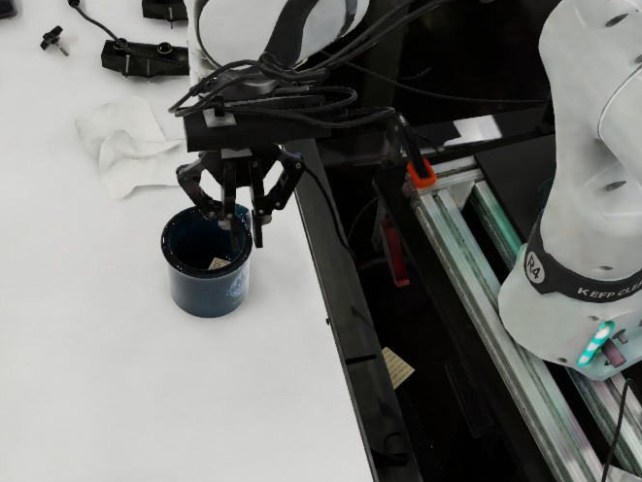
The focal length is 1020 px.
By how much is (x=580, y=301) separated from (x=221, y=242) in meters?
0.42

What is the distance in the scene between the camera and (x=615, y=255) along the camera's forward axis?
1.00m

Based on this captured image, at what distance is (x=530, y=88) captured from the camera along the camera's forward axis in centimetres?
257.7

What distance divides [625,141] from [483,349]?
0.39 meters

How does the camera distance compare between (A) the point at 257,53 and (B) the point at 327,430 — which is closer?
(A) the point at 257,53

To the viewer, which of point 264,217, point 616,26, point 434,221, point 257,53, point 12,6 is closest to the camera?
point 257,53

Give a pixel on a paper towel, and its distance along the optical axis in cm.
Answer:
[139, 170], 131.9 cm

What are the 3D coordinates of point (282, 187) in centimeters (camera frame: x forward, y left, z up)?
(106.1, 4.1, 5.6)

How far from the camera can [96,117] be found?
4.445 ft

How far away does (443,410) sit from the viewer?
2.02 metres

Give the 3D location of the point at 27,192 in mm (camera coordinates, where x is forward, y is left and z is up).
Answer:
(1298, 380, 63)

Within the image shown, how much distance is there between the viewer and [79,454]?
3.549 ft

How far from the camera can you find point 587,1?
914 millimetres

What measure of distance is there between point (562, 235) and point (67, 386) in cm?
56.1

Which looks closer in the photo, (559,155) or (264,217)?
(559,155)

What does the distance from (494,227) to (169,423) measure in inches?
18.45

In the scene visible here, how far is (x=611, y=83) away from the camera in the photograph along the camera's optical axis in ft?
2.88

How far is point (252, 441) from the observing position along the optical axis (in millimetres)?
1104
